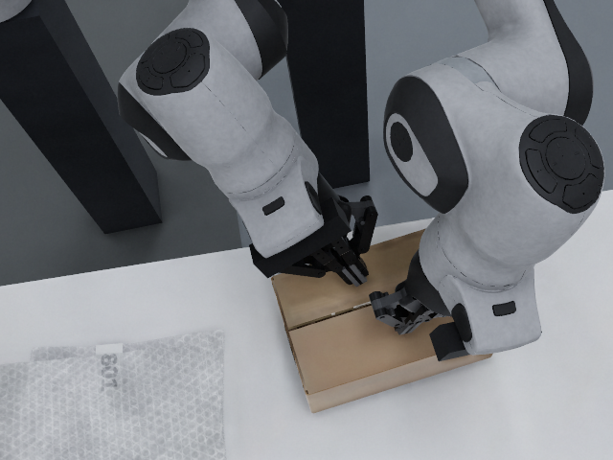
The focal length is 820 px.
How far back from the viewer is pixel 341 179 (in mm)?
1907

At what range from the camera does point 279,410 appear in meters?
0.97

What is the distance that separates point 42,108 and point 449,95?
102.9 centimetres

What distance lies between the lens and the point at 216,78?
25.92 inches

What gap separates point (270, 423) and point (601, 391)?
0.38 m

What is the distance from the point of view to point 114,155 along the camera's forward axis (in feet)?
5.38

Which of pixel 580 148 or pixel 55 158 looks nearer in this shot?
pixel 580 148

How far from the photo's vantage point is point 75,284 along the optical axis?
41.67 inches

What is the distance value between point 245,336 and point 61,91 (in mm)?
657

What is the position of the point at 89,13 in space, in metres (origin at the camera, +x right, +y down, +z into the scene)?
(-0.588, -0.585, 2.221)

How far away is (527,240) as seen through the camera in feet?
1.95

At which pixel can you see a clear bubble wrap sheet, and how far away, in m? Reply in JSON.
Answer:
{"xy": [208, 336], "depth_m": 1.003}

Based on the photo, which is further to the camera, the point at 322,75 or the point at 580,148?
the point at 322,75

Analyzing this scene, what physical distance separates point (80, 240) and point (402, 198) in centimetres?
76.6

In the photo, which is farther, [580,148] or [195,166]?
[195,166]

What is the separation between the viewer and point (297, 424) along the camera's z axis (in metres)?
0.96

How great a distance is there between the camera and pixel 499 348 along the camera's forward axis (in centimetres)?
67.4

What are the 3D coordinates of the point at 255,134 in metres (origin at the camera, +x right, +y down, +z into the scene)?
(-0.043, -0.080, 0.694)
